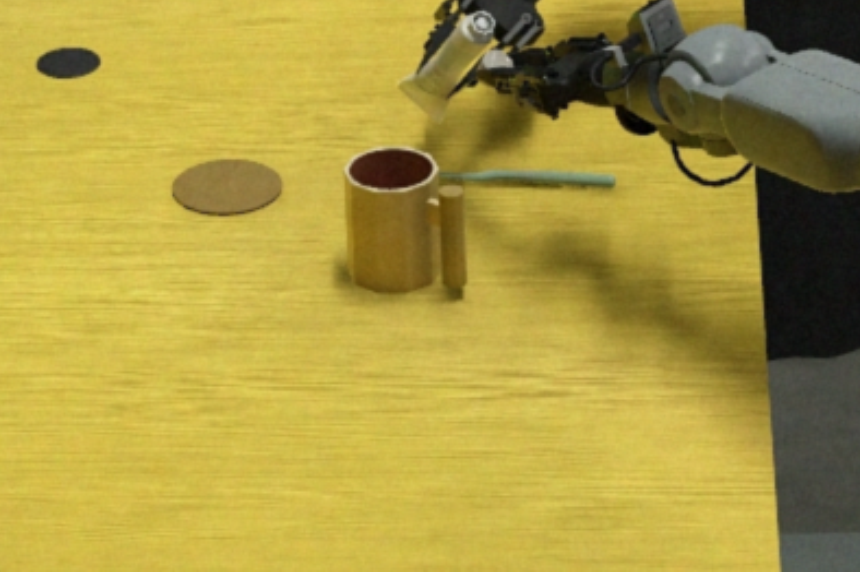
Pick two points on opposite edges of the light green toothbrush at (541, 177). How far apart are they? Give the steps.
Actual size ≈ 15.3 cm
Edge pixels: (448, 172), (615, 181)
Apparent size = √((615 − 448)² + (181 − 172)²) = 167 px
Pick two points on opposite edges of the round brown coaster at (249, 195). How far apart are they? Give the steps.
Actual size ≈ 9.9 cm
Edge pixels: (172, 187), (281, 187)
Apparent size = 281 − 172 = 109 px
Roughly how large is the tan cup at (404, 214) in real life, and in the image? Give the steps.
Actual size ≈ 12.9 cm
Edge pixels: (402, 146), (408, 292)
Apparent size = √((408 − 402)² + (292 − 146)²) = 146 px
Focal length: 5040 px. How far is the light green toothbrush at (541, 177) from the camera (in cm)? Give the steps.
Distance from the camera = focal length × actual size ÷ apparent size = 5040 × 15.3 ÷ 167 = 461.7 cm
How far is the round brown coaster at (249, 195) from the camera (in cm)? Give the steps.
Distance from the camera = focal length × actual size ÷ apparent size = 5040 × 9.9 ÷ 109 = 457.8 cm
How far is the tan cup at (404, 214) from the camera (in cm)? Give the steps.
Distance from the camera = focal length × actual size ÷ apparent size = 5040 × 12.9 ÷ 146 = 445.3 cm
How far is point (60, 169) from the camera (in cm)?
465.0
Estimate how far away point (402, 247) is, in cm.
439.9
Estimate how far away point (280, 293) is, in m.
4.431
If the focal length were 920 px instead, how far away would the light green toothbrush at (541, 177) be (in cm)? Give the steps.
Distance from the camera = focal length × actual size ÷ apparent size = 920 × 15.3 ÷ 167 = 84.3 cm
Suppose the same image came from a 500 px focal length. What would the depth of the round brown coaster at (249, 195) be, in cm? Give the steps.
Distance from the camera = focal length × actual size ÷ apparent size = 500 × 9.9 ÷ 109 = 45.4 cm
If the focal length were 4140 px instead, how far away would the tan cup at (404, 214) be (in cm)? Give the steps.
Distance from the camera = focal length × actual size ÷ apparent size = 4140 × 12.9 ÷ 146 = 365.8 cm
